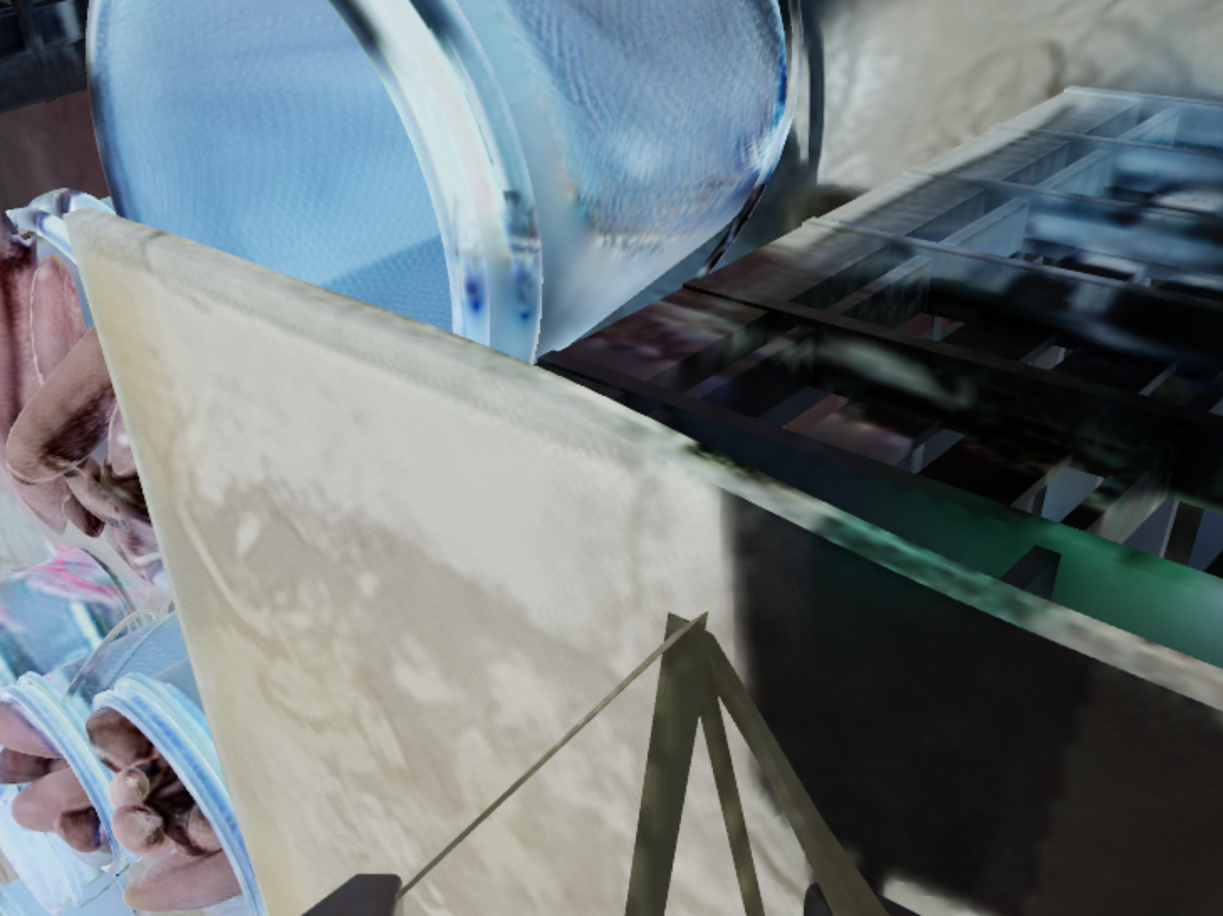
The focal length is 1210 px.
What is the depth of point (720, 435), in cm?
22.8
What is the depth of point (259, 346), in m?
0.215
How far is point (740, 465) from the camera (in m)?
0.153
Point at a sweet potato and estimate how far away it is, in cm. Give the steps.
Position in the image: (86, 411)
Edge pixels: (38, 390), (101, 442)
Span in pixels = sqrt((101 - 38)**2 + (442 - 390)**2) = 82 px
Physical span ~ 4.0 cm
Depth = focal length * physical span / span in pixels = 1210 * 4.0 / 82 = 59.0 cm
